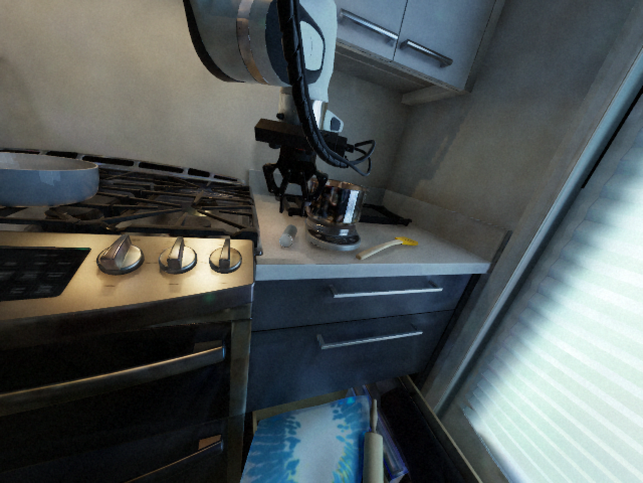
- From this vantage point, how far off is the range knob at (176,264), in cm? Reply in plain English.
- That's 31.1 cm.
- What distance separates the open drawer at (440,432) from the point at (43,306), in cm? Reply in plain English.
- Around 106.4 cm, point to point.
- Work out how far the open drawer at (440,432) is from the camera's viewpoint. [cm] Reply in plain English.
- Somewhere near 74.3 cm.
- From the camera, how far is the point at (360,353), in cm? Reply in plain English.
- Somewhere near 68.0 cm.
- Estimate the true distance between the point at (114,147) and the range knob at (176,264). [cm] Reply in plain English.
- approx 79.2 cm
